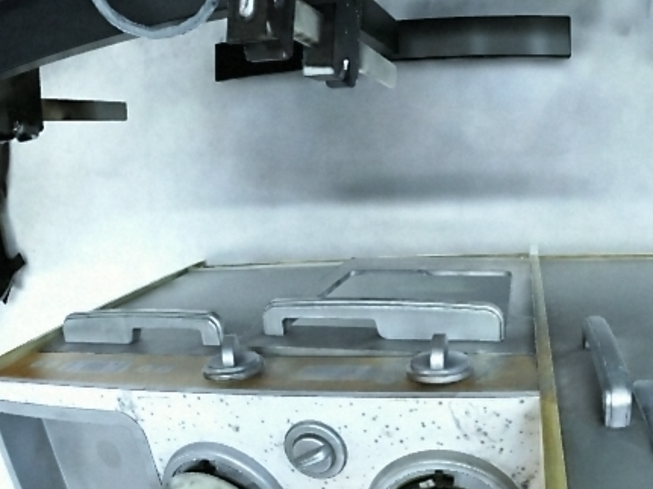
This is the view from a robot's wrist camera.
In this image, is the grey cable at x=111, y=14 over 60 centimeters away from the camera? No
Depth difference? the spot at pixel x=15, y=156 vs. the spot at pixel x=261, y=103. 22.6 centimeters
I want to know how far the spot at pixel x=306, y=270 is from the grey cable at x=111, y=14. 72.1 centimeters
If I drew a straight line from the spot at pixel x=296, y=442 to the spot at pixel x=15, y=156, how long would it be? 114.1 centimeters
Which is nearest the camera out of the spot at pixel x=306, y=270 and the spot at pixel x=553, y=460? The spot at pixel x=553, y=460
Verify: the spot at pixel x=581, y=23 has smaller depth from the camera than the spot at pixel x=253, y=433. No
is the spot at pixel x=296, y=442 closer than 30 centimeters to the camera No
